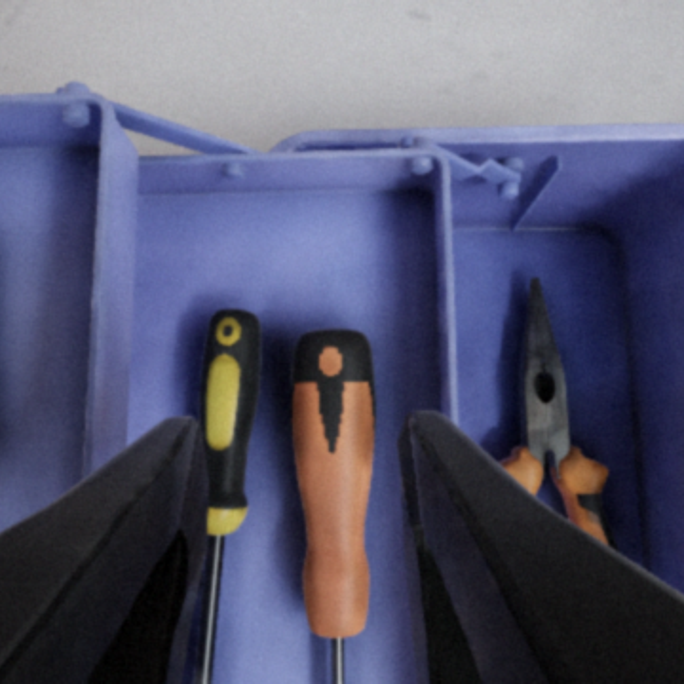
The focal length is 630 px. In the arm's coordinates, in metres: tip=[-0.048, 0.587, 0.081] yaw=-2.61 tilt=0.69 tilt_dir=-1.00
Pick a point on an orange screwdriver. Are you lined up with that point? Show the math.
Orange screwdriver: pixel (339, 565)
Spot straight below the gripper: (324, 447)
Gap right in the picture: about 0.004 m
Gap up in the picture: about -0.030 m
Picture right, in the arm's axes = (cos(yaw), sin(yaw)) = (cos(-2.61), sin(-2.61)) = (-0.862, -0.507)
Picture up, in the arm's axes = (-sin(yaw), cos(yaw)) = (0.507, -0.862)
Move = gap right * picture right + gap up * picture up = 0.004 * (-0.862, -0.507) + (-0.030) * (0.507, -0.862) = (-0.019, 0.024) m
Target = tip + move = (-0.048, 0.587) + (-0.019, 0.024) = (-0.067, 0.611) m
Length of the move = sqrt((-0.019)^2 + 0.024^2) = 0.031 m
Lined up (within 0.02 m)? 0.031 >= 0.02, so no
